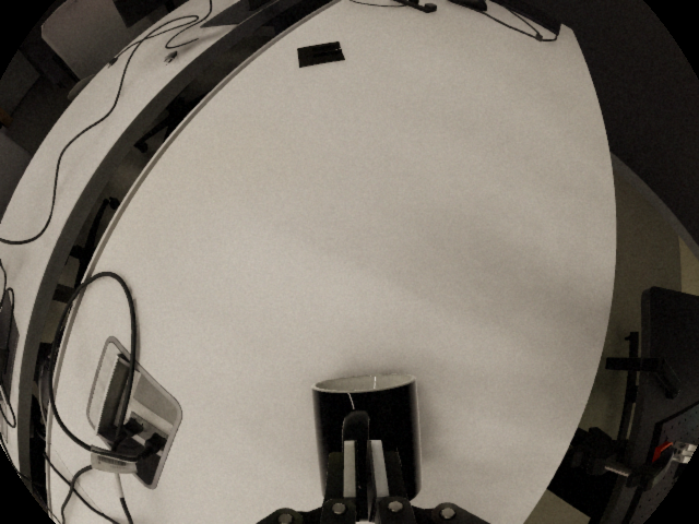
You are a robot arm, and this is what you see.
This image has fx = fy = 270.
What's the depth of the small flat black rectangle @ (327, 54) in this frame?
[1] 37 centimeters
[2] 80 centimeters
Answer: [1]
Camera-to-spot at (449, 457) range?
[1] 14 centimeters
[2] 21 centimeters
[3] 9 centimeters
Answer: [2]
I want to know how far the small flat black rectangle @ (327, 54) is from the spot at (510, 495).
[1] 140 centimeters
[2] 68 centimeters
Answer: [2]
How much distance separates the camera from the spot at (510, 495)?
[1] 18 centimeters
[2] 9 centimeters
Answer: [1]
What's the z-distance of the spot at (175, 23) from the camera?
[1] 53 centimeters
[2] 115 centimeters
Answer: [1]
